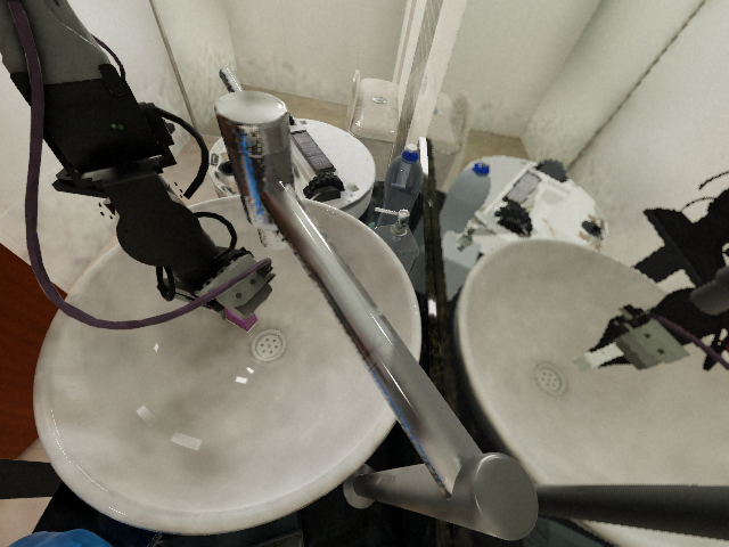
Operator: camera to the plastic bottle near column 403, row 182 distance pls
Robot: 46.9 centimetres.
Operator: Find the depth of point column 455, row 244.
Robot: 37.1 centimetres.
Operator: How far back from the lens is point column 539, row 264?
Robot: 19.9 centimetres.
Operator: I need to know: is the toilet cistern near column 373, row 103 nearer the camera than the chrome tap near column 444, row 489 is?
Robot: No.
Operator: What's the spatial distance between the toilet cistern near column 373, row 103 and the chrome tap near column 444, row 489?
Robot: 119.9 centimetres.
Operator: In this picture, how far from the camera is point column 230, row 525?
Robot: 25.1 centimetres.
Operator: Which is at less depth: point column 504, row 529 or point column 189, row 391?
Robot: Point column 504, row 529.
